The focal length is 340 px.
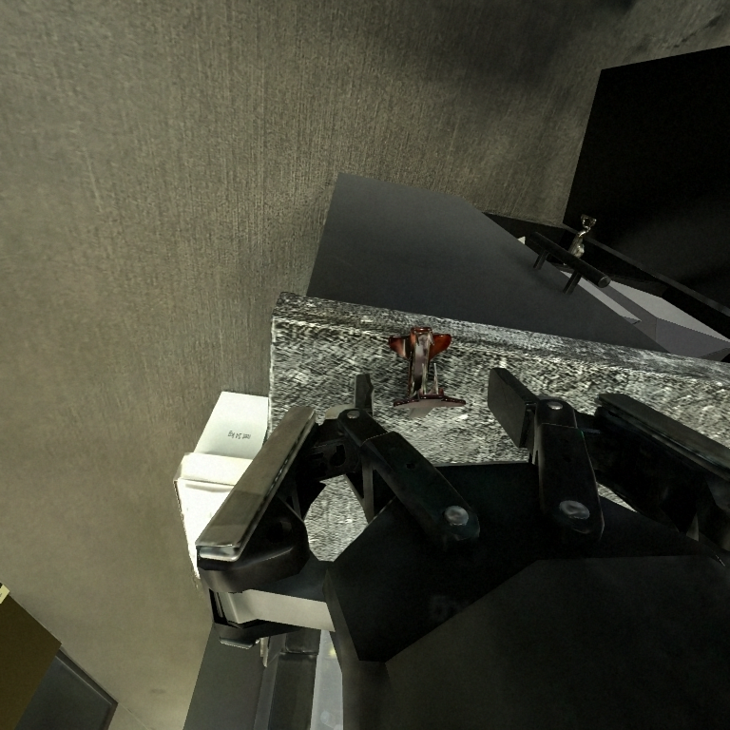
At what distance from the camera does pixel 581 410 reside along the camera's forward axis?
23.8 cm

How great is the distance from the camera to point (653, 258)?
2.047ft

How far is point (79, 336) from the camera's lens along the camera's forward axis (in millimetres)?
1170

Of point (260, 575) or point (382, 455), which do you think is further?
point (382, 455)

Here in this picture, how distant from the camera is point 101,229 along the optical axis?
96.8 centimetres

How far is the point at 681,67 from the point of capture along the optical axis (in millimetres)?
544

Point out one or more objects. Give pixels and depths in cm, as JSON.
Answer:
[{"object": "dark red staple remover", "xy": [419, 361], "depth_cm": 20.2}]

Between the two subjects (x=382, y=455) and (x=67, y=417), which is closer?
(x=382, y=455)

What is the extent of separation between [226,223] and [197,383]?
63.4 centimetres

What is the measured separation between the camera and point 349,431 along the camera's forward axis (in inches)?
4.52

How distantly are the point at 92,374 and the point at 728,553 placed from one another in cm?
161.9

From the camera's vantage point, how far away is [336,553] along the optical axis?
1.153 ft

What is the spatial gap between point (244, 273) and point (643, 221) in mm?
992

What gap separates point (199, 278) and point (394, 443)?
3.728 feet

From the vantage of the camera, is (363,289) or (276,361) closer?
(276,361)

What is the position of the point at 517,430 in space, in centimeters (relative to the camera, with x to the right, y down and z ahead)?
(6.3, 2.7, 13.9)

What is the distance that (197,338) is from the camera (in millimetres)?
1187

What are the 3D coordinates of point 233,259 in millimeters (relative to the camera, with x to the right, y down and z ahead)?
(-401, -320, 1029)
